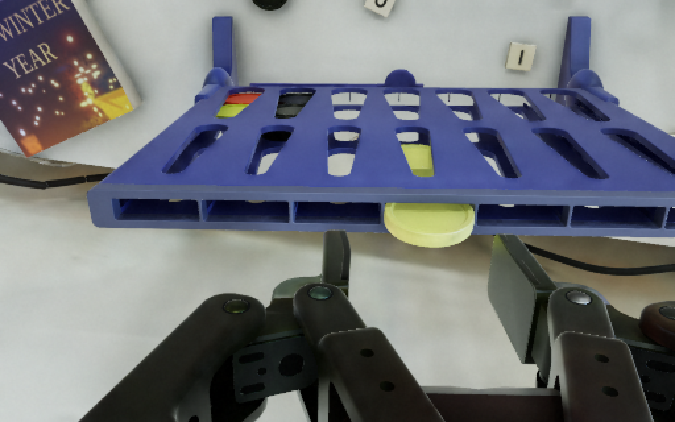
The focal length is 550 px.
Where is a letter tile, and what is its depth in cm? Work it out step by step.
Position in the image: (518, 56)
Endpoints: (507, 54), (533, 58)
Apparent size = √((533 - 507)² + (58 - 54)²) = 26 px
Physical size ≈ 2.0 cm
Distance from the camera = focal length · physical size / apparent size = 550 · 2.0 / 26 = 42.3 cm
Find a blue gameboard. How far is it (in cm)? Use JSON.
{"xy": [603, 157], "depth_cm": 24.2}
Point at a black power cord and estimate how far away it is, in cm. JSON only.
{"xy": [654, 268], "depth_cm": 47.1}
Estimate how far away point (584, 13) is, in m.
0.403
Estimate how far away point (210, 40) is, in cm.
42.3
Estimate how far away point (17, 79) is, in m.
0.415
